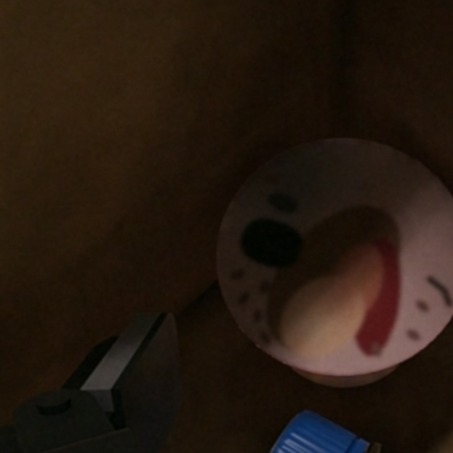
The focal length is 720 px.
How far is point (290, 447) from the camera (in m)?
0.175
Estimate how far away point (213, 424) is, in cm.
21.6
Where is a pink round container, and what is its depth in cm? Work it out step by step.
Pixel: (292, 240)
Opposite edges: (255, 344), (430, 170)
Size in pixels = sqrt((430 - 255)^2 + (344 - 170)^2) = 247 px
Actual size: about 6.1 cm
Distance from the camera = focal length * actual size / size in pixels = 720 * 6.1 / 247 = 17.8 cm
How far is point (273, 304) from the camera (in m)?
0.172
